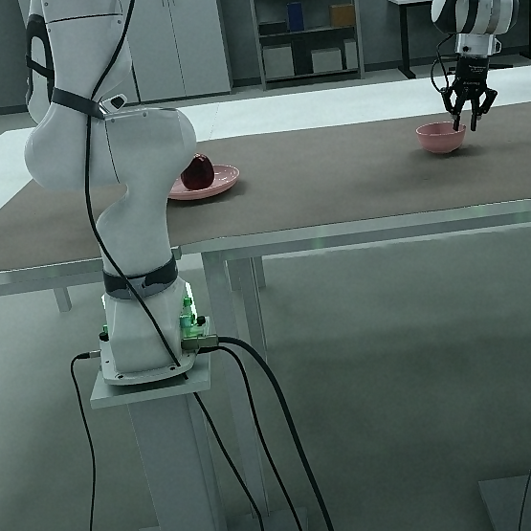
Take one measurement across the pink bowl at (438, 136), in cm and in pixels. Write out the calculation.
True size: about 10.8 cm
Edge pixels: (418, 138), (464, 138)
Apparent size = 464 - 418 = 46 px
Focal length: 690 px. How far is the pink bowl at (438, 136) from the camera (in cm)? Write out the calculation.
Depth = focal length * true size / apparent size = 690 * 10.8 / 46 = 162.0 cm
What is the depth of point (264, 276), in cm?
281.6
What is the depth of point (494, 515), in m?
1.565
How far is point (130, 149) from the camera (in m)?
1.033
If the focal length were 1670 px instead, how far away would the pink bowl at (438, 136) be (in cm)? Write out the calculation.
Depth = focal length * true size / apparent size = 1670 * 10.8 / 46 = 392.1 cm
